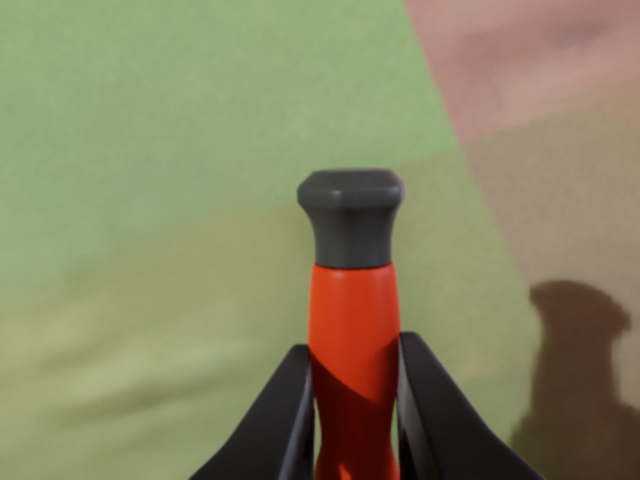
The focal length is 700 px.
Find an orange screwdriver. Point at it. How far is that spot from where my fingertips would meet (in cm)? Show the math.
Where the fingertips would meet: at (355, 368), depth ≈ 11.5 cm
Orange screwdriver: at (360, 436), depth ≈ 10.8 cm
Forward = object depth − fingertip depth = 10.8 − 11.5 = -0.7 cm
Right of the fingertips ≈ 0.1 cm
Down from the fingertips ≈ 0.9 cm
Straight-line distance = √(forward² + right² + down²) = √((-0.7)² + 0.1² + 0.9²) = 1.1 cm
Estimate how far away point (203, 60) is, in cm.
16.2
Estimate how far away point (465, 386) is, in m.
0.171
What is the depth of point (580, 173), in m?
0.162
